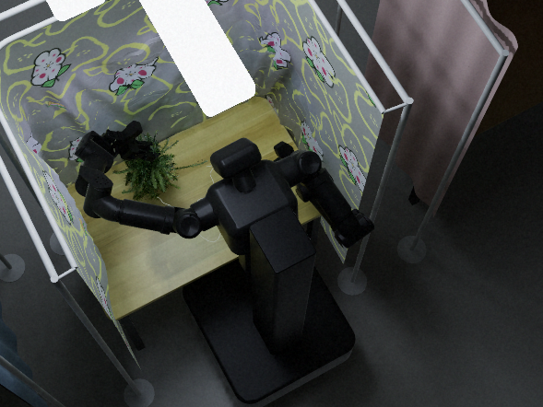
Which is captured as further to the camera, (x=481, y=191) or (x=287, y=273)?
(x=481, y=191)

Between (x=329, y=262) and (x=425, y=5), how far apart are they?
1.621 m

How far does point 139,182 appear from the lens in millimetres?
3660

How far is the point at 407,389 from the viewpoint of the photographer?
4420 millimetres

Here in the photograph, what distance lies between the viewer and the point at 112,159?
333.8cm

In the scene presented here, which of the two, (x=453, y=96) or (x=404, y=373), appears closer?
(x=453, y=96)

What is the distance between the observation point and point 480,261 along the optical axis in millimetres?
4635

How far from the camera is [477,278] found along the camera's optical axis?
4.605 m

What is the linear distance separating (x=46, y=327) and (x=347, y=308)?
1.407 m

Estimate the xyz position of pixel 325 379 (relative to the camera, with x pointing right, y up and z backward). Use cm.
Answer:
(24.8, -80.7, -443.1)

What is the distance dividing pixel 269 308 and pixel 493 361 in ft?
4.850

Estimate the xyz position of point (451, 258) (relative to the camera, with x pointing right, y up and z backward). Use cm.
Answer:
(85.9, -26.2, -463.8)

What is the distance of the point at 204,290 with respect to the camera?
4.239m

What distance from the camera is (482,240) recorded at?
467.0 centimetres

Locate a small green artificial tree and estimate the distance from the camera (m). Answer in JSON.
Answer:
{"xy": [161, 181], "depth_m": 3.615}

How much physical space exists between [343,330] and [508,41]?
5.447 ft

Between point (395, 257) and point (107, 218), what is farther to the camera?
point (395, 257)

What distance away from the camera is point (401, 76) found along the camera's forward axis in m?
3.869
